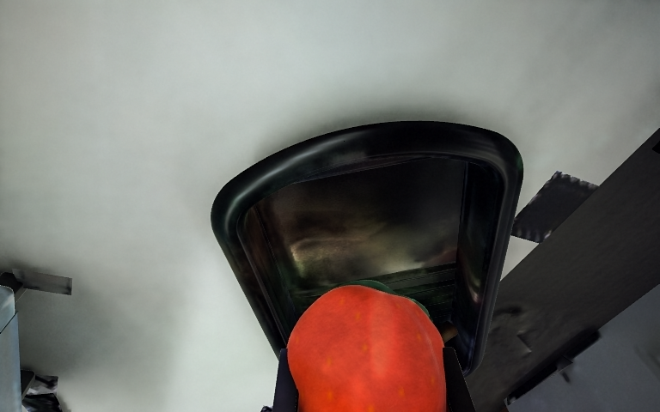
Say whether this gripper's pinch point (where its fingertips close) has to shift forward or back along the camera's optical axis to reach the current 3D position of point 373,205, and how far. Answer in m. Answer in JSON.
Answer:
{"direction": "forward", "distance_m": 0.082}

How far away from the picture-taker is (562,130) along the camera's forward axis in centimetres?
18.1

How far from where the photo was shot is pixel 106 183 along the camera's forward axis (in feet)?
0.58

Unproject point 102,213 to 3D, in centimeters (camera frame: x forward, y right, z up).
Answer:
(18.9, -12.7, -0.4)

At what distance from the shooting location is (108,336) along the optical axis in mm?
257

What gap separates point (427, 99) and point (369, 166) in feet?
0.15

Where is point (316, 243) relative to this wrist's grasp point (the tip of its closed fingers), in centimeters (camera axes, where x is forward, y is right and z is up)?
(9.6, -2.1, 3.0)

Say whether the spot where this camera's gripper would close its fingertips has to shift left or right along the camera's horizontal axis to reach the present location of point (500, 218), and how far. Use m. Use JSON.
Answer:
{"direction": "right", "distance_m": 0.075}

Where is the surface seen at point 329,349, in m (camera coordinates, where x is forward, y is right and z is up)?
(0.094, 0.000, -0.040)

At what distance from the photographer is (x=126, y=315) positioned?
24.4cm

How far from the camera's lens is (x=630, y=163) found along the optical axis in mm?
1156

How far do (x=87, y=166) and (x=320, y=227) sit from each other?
12.7 cm

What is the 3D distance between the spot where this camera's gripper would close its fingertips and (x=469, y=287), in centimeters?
13.0

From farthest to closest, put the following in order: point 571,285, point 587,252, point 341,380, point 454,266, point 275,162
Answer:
point 571,285, point 587,252, point 454,266, point 275,162, point 341,380

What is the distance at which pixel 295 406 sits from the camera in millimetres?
94

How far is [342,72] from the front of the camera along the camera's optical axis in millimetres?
154

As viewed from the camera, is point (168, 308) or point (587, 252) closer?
point (168, 308)

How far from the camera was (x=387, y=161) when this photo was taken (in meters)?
0.15

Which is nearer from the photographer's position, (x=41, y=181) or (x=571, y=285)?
(x=41, y=181)

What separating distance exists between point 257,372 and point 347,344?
0.822 feet

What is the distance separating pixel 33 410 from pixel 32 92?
314mm

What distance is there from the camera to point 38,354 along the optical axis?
264 mm

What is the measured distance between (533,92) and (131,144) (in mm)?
200

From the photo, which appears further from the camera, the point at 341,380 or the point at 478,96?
the point at 478,96

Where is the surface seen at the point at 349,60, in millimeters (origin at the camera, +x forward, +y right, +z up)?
(151, 9, 65)

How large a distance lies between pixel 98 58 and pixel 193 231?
99 mm

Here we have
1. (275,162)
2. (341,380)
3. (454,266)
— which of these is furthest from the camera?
(454,266)
